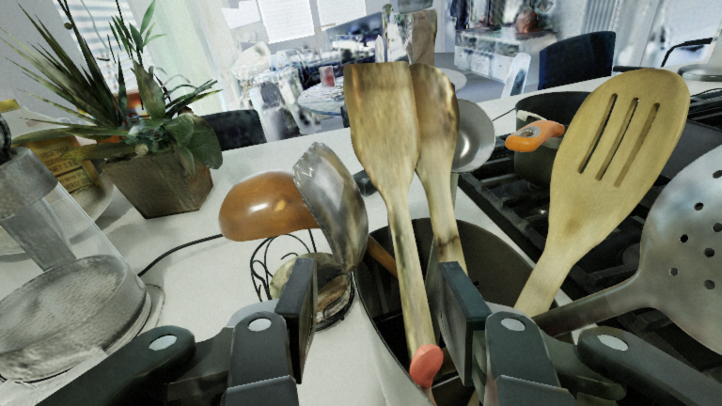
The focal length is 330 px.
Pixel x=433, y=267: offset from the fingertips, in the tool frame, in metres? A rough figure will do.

It's 0.06 m right, 0.07 m down and 0.15 m forward in the gripper's frame.

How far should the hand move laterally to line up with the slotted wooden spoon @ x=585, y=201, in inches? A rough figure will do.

From here, 5 in right.

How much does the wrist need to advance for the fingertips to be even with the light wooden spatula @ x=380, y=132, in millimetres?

Looks like 160 mm.

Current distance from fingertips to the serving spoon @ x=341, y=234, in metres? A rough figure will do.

About 0.10 m.

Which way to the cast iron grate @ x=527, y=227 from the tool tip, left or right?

The cast iron grate @ x=527, y=227? right.

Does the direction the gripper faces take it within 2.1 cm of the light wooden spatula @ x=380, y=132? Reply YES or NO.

NO

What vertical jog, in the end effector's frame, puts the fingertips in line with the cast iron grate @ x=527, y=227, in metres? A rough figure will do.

It's 0.09 m down.

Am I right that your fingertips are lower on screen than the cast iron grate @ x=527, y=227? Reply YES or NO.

YES.

